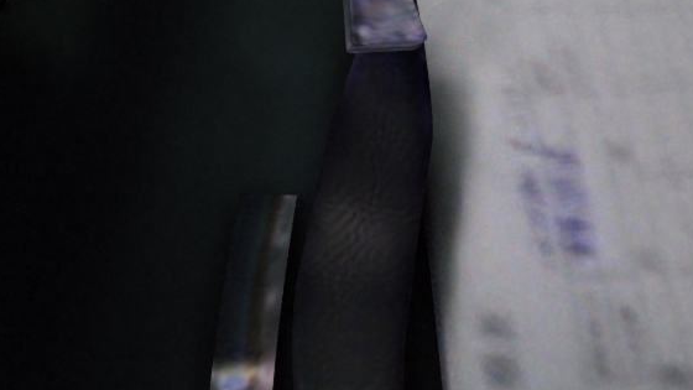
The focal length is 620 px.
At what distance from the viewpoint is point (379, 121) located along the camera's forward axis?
0.13 meters

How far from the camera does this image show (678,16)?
0.15 meters

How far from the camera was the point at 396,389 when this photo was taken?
109 mm

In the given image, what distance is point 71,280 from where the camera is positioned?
0.420ft

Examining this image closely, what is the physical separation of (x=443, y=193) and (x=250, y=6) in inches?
2.65

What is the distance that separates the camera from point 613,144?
5.46 inches

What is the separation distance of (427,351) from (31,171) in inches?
3.77

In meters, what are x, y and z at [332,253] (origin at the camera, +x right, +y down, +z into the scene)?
(-0.003, 0.011, 0.120)

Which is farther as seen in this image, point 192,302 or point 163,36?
point 163,36

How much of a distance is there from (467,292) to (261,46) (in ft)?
0.25

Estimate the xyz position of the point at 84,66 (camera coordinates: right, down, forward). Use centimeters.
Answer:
(-6.3, -3.1, 14.6)

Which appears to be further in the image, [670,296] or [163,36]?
[163,36]

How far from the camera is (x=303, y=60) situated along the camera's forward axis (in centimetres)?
14.8

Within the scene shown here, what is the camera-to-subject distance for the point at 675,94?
0.472 ft

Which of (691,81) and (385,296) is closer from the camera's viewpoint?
(385,296)

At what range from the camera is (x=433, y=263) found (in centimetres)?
12.8

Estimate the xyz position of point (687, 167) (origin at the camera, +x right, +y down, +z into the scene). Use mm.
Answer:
(73, -6, 137)

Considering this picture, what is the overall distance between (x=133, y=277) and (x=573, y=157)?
9.8 centimetres

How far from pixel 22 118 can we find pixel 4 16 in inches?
1.18

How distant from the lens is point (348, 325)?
114mm

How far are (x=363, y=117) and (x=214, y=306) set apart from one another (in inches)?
1.96
